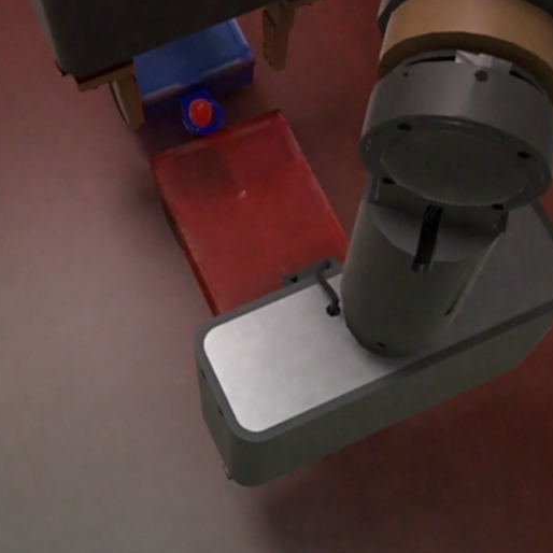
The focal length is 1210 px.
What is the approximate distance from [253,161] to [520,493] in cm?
21.3

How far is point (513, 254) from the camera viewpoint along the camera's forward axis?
0.451 meters

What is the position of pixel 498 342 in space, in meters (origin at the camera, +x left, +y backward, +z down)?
(-0.083, -0.453, 0.025)

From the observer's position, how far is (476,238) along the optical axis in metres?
0.345

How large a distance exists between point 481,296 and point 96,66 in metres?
0.195

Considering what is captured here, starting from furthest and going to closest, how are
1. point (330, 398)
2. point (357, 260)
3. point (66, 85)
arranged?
point (66, 85)
point (330, 398)
point (357, 260)

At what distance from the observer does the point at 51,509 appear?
0.593m

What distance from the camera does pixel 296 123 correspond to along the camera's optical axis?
26.64 inches

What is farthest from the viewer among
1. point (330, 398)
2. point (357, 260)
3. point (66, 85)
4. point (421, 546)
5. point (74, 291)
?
point (66, 85)

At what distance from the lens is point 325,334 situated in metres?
0.436

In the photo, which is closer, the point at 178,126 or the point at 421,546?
the point at 421,546

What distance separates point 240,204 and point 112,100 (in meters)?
0.120

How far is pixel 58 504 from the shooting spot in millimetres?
594

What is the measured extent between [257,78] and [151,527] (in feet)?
0.847

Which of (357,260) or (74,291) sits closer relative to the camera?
(357,260)

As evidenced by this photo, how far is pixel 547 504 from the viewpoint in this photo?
60.5cm

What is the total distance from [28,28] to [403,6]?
0.417 metres

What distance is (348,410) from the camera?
1.442ft

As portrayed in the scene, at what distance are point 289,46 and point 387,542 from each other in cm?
28.4

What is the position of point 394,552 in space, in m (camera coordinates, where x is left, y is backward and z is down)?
(-0.057, -0.593, 0.134)

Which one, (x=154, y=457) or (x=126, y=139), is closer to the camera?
(x=154, y=457)

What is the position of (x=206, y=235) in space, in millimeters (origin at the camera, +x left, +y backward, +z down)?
(35, -600, -21)

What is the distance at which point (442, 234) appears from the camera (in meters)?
0.345
